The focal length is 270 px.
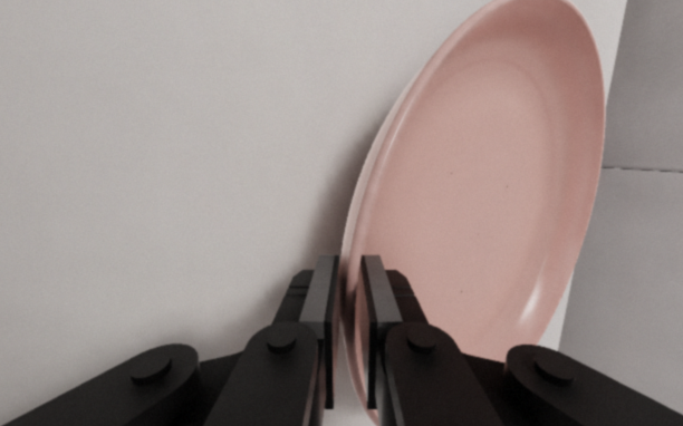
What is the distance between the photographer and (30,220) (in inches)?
2.80

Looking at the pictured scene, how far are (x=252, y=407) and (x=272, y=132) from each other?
0.084 meters

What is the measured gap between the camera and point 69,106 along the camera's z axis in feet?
0.231

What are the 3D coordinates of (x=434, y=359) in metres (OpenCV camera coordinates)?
(0.015, 0.023, 0.042)

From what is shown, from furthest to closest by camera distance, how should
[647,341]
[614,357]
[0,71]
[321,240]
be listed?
[614,357] → [647,341] → [321,240] → [0,71]

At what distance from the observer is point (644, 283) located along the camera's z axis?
293mm

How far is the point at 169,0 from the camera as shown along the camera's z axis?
2.99 inches

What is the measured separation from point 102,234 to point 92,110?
34 mm

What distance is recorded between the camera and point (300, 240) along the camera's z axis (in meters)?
0.112

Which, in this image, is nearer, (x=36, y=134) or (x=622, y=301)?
(x=36, y=134)

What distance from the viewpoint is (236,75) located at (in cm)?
8.8

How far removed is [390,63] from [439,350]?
0.115m

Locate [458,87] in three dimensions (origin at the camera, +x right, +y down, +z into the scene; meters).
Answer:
(0.048, -0.051, 0.108)

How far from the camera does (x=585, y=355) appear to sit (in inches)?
14.27

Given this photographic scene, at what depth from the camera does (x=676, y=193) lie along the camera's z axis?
0.257m

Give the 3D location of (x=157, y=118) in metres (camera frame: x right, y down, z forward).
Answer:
(-0.054, -0.028, 0.080)

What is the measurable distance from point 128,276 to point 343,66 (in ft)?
0.342

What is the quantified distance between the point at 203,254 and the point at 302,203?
4.0 cm

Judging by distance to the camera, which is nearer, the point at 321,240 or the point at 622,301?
the point at 321,240

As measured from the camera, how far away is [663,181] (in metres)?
0.263

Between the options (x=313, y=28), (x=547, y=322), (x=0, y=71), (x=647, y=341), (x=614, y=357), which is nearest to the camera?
(x=0, y=71)

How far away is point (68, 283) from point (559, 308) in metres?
0.410
